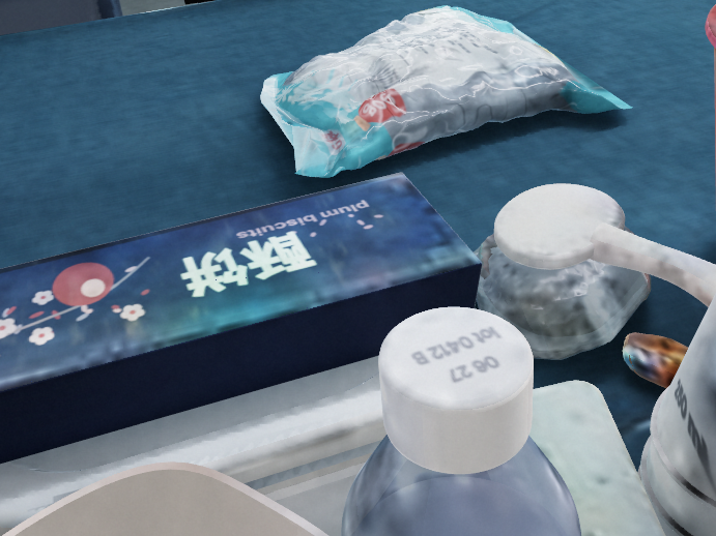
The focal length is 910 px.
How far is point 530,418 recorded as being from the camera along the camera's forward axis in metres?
0.201

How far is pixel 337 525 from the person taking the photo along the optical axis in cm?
30.3

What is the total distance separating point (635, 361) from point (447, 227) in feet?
0.422

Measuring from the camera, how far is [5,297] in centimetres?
27.0

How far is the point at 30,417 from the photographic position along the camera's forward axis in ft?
0.809

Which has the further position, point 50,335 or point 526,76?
point 526,76

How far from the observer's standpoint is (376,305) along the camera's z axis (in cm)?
26.5

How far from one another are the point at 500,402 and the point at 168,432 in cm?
11.6

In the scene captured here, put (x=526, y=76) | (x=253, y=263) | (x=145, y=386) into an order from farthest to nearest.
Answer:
(x=526, y=76) > (x=253, y=263) > (x=145, y=386)

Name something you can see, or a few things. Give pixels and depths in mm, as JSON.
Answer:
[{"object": "dark blue box", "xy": [244, 279], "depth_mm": 270}, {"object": "snack bag", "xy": [464, 70], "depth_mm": 544}]

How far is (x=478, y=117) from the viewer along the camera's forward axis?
0.533 metres

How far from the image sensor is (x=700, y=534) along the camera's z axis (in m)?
0.293

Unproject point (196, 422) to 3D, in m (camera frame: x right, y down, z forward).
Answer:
(-0.047, 0.045, 0.267)

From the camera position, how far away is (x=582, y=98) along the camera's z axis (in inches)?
21.57

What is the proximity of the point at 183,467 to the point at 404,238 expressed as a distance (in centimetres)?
9.5

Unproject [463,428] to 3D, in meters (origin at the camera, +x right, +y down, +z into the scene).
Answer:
(0.022, 0.033, 0.189)

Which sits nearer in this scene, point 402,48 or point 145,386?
point 145,386

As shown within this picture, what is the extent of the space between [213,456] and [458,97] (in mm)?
328
